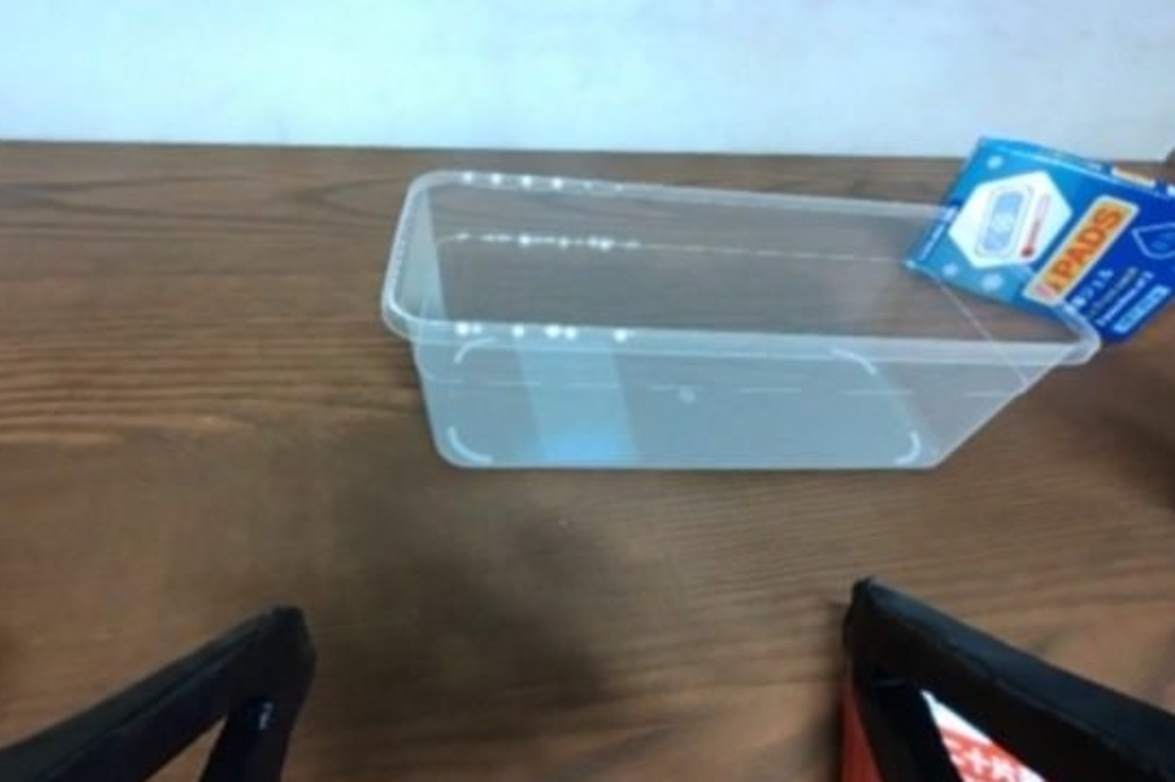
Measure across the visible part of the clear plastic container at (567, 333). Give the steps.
True size ≈ 15.5 cm
Edges: (739, 469), (743, 191)
Apparent size = √((743 - 739)² + (469 - 191)²) = 278 px
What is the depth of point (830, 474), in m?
0.307
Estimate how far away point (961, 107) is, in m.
0.623
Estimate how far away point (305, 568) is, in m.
0.238
